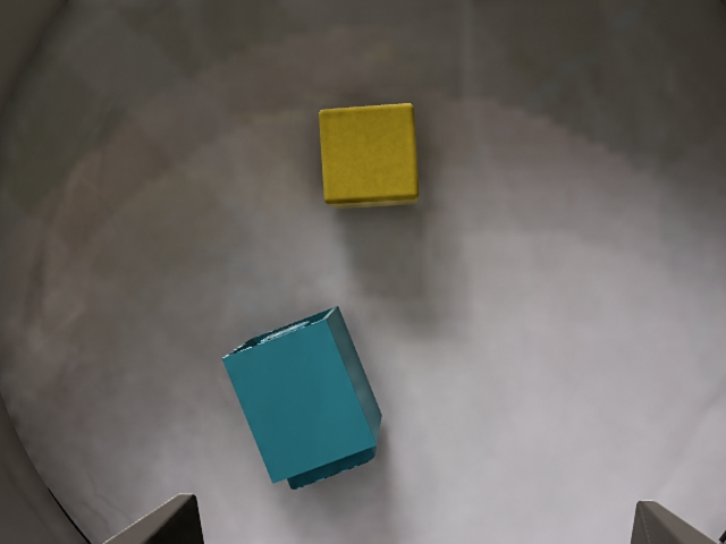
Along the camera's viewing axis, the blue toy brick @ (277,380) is 179 mm out.
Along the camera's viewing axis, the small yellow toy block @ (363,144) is 179 mm out.
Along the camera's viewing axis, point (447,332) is 204 mm out.
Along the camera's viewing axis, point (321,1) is 203 mm out.
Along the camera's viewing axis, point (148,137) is 211 mm out.
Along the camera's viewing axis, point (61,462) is 219 mm out.
